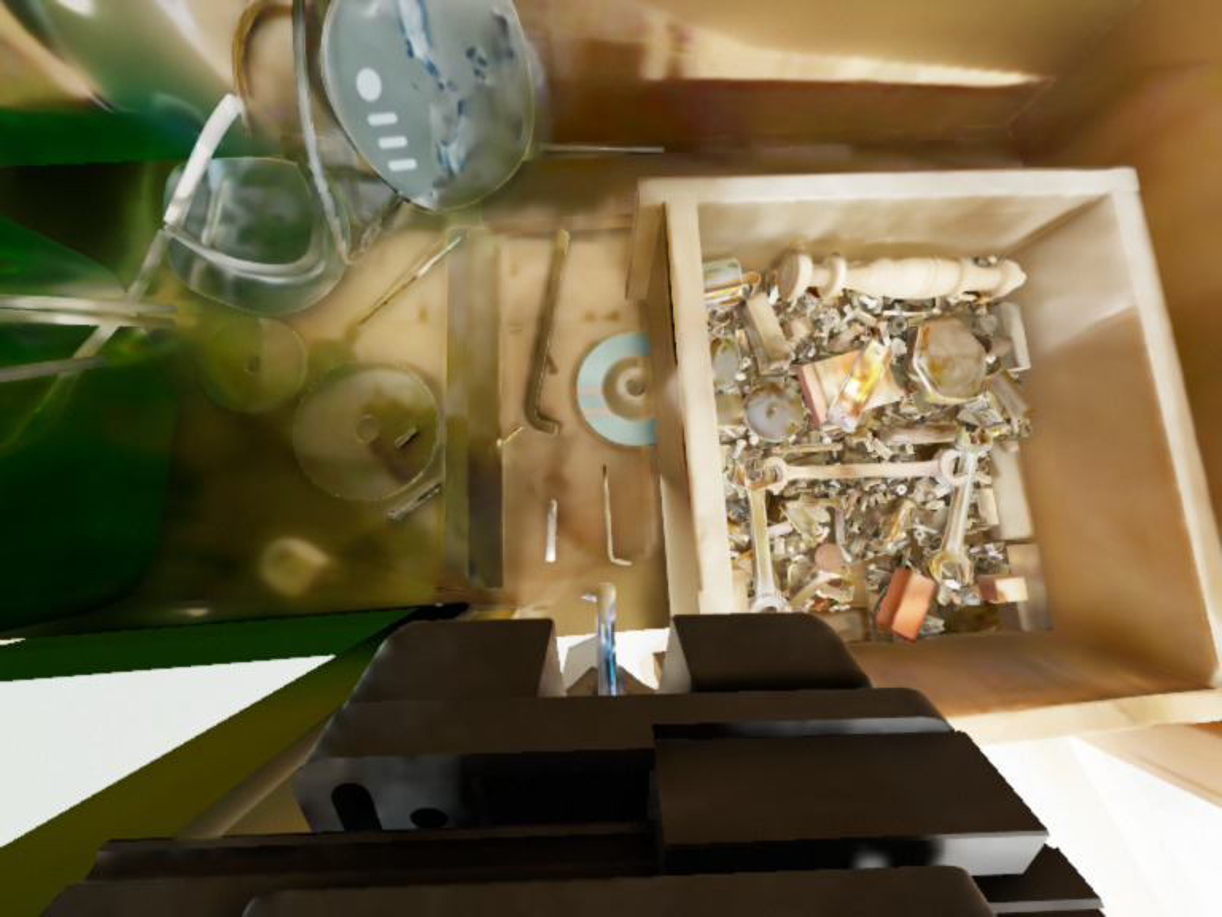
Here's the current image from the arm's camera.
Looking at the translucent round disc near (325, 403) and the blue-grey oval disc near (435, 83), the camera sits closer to the blue-grey oval disc.
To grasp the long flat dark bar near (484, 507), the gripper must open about 0.048 metres.
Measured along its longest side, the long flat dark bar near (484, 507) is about 0.307 metres.
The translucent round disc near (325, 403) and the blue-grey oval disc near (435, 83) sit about 0.245 metres from each other.
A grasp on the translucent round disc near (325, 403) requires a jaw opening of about 0.118 metres.
